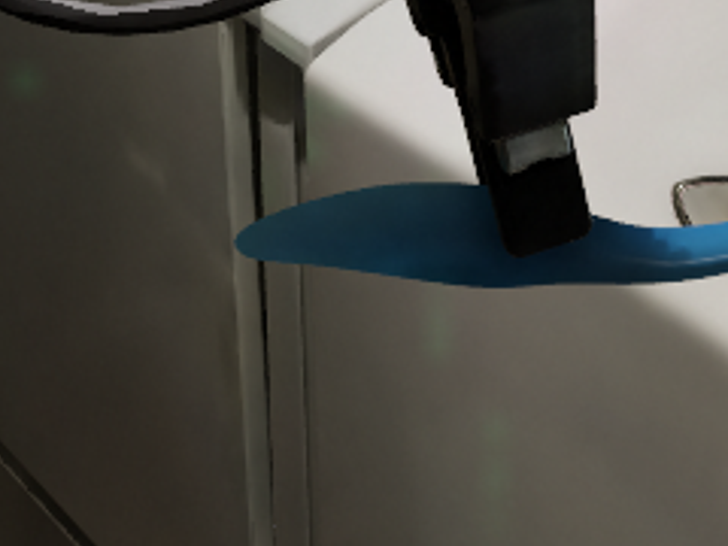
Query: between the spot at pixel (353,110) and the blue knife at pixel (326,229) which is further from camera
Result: The spot at pixel (353,110).
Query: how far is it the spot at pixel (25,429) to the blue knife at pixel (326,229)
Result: 43.1 inches.
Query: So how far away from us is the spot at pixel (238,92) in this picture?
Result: 52.4 inches.
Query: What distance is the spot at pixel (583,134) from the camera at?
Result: 41.9 inches.
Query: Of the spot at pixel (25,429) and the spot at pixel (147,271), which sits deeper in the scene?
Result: The spot at pixel (25,429).
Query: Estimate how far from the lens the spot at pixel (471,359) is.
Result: 44.0 inches.
